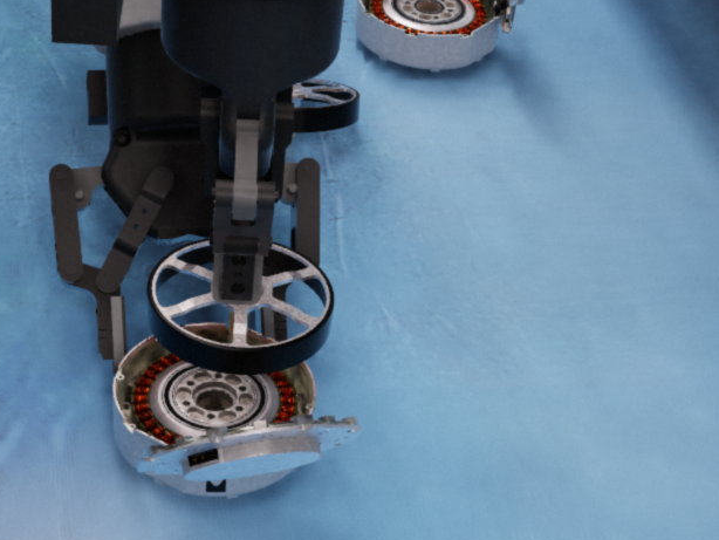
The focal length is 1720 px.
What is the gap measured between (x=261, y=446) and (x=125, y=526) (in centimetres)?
11.8

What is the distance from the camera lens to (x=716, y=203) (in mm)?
1044

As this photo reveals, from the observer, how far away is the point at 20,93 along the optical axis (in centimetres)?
107.4

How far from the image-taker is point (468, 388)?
889 millimetres

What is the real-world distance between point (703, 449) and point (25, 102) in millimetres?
470

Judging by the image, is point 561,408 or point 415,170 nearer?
point 561,408

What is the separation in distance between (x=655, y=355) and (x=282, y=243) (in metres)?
0.217

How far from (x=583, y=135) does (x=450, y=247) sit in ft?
0.519

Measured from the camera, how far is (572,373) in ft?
2.972

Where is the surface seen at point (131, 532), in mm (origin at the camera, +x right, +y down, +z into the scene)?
(-104, 120, 789)

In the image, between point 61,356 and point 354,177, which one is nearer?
point 61,356

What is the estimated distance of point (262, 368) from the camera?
0.776 m

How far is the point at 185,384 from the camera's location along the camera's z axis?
82.7 centimetres

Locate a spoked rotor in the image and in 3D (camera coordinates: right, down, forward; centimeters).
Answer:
[290,259], at (-3.3, -0.5, 83.4)

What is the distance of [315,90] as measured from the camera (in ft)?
3.461

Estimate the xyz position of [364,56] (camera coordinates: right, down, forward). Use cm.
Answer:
(0.4, -14.2, 114.6)

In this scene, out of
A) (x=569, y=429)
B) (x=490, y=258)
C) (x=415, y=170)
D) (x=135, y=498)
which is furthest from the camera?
(x=415, y=170)

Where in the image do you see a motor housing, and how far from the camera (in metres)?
(465,7), 1.149 metres

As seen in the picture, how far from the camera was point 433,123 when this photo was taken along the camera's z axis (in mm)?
1088
